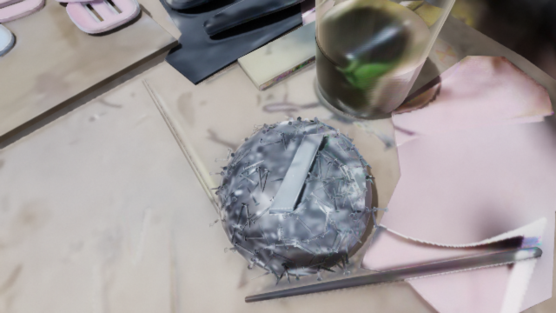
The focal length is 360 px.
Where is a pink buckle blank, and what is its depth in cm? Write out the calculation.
Pixel: (109, 22)
Endpoints: (68, 16), (134, 16)
Span in the image = 134 - 68 = 66 px
Physical span: about 4.4 cm
Depth = focal length * physical span / span in the image = 360 * 4.4 / 66 = 24.0 cm
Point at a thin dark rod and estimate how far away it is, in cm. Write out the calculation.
Pixel: (397, 276)
Endpoints: (245, 299), (541, 251)
Span in the image = sqrt((541 - 245)^2 + (299 - 251)^2) = 300 px
Physical span: about 15.8 cm
Depth = focal length * physical span / span in the image = 360 * 15.8 / 300 = 19.0 cm
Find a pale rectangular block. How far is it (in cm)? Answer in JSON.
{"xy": [269, 59], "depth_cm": 25.7}
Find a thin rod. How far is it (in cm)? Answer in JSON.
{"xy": [149, 92], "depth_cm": 24.1}
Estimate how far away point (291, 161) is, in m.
0.187
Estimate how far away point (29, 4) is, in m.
0.260
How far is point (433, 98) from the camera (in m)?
0.253
